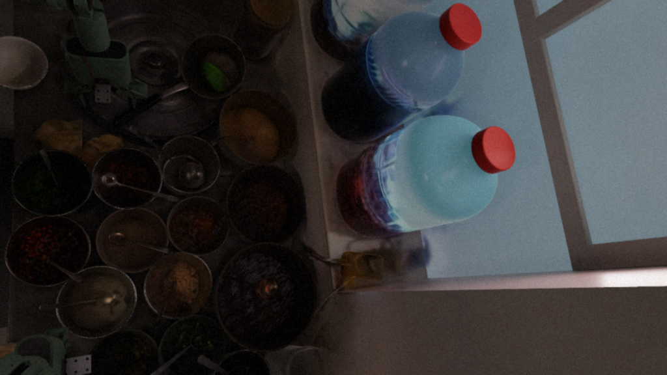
Operator: From this vantage point, how far off is the yellow-orange sauce pot at (272, 141)? In mm, please. Number only.
Robot: 1137
Operator: Hey, which is nearer the camera, pixel (389, 4) or pixel (269, 149)?
Robot: pixel (389, 4)
Operator: For this image, determine the depth of pixel (0, 99). In mm, please. Number only.
Robot: 1560
Operator: I'm trying to figure out if pixel (268, 262) or pixel (114, 51) is closer to the camera. Which?
Robot: pixel (114, 51)
Operator: please estimate depth for pixel (276, 152)
In mm, please. Number only.
Robot: 1136
Operator: The yellow-orange sauce pot at (272, 141) and pixel (268, 262): distance? In mm, please. Number only.
Robot: 319
Operator: dist pixel (0, 99) to pixel (269, 149)? In mm, please. Number only.
Robot: 1157
